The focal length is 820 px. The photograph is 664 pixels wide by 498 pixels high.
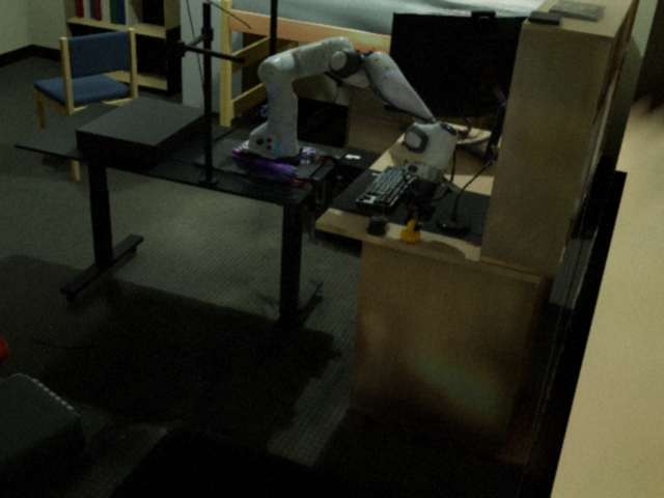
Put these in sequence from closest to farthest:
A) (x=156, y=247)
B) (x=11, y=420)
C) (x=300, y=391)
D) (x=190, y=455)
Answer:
1. (x=11, y=420)
2. (x=190, y=455)
3. (x=300, y=391)
4. (x=156, y=247)

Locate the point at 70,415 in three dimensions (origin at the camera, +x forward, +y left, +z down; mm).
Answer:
(2733, 871, 554)

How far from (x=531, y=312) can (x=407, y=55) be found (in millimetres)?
1199

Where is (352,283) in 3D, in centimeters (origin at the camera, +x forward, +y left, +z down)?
(396.4, -9.8, 16.8)

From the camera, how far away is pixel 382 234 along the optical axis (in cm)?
276.6

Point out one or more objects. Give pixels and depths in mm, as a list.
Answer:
- dark grey box (144,139): 3218 mm
- keyboard (392,176): 3118 mm
- black gooseneck microphone (452,220): 2833 mm

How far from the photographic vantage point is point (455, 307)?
2781mm

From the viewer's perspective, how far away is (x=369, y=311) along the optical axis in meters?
2.925

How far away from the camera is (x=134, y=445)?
289.8 centimetres

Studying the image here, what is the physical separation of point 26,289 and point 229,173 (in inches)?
48.71

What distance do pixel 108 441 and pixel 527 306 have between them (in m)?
1.527

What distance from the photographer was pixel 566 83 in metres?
2.313

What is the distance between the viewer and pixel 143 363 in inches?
130.37

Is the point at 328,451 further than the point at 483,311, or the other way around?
the point at 328,451

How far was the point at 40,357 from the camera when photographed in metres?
3.304

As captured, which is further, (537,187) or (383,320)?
(383,320)

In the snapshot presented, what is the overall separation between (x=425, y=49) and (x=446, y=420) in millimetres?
1461

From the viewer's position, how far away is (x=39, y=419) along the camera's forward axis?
2701 millimetres
